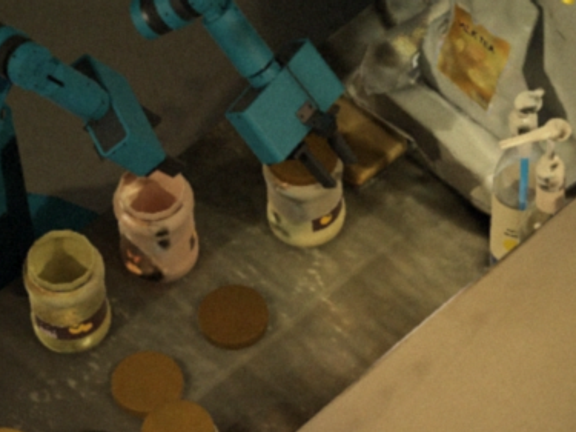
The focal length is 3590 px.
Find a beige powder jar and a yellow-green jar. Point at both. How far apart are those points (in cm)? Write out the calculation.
Beige powder jar: at (294, 214), depth ~ 460.8 cm
Yellow-green jar: at (62, 319), depth ~ 452.0 cm
Offset in the image plane ~ 31.9 cm
Depth offset = 460.8 - 452.0 = 8.8 cm
Straight-line distance = sqrt(offset in the image plane**2 + depth offset**2) = sqrt(31.9**2 + 8.8**2) = 33.1 cm
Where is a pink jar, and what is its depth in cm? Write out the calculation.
Position in the image: (155, 232)
Opposite edges: (120, 229), (193, 222)
Size in the image = sqrt((193 - 120)**2 + (229 - 222)**2) = 73 px
Physical size ~ 9.4 cm
Depth = focal length * physical size / size in the image = 3590 * 9.4 / 73 = 462.3 cm
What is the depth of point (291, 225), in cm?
463.1
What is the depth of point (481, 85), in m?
4.633
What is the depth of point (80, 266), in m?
4.590
